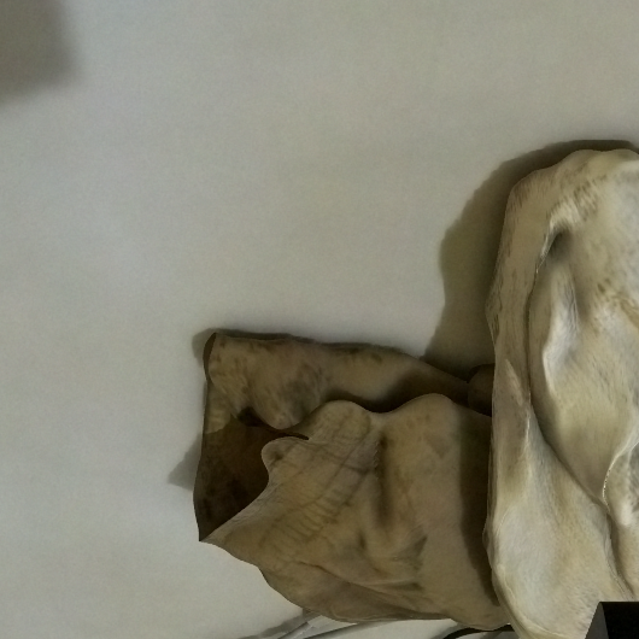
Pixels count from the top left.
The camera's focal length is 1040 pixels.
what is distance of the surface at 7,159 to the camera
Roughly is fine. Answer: 0.33 meters
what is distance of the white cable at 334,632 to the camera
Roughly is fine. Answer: 0.54 meters
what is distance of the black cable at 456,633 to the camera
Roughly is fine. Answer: 0.55 meters
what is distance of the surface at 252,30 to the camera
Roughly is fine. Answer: 0.30 meters
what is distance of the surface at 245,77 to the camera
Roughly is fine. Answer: 0.31 meters
